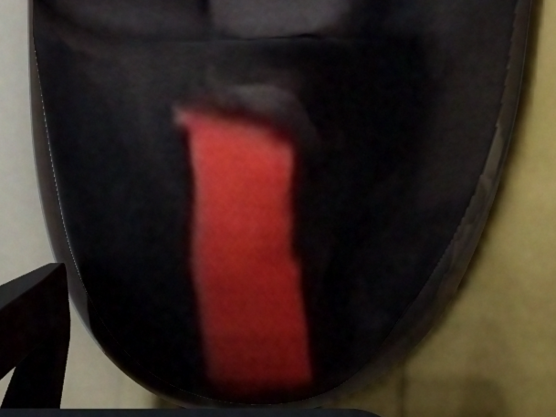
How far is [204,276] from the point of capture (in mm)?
190

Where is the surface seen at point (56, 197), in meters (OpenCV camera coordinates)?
(-0.042, -0.002, 0.202)

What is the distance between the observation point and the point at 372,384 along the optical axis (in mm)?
239

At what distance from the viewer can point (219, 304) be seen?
7.56 inches

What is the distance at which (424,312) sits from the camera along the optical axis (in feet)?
0.681

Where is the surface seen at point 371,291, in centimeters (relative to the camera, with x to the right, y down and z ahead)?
(1.7, 1.5, 20.2)

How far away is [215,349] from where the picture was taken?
0.195m

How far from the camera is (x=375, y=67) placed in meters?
0.187

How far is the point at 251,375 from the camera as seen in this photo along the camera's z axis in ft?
0.645

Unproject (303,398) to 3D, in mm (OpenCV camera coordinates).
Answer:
(5, 35, 201)

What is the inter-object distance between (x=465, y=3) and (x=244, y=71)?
0.043 m

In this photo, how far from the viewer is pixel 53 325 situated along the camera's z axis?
176 mm

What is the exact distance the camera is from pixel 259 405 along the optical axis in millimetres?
209

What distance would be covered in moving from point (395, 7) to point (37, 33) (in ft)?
0.212
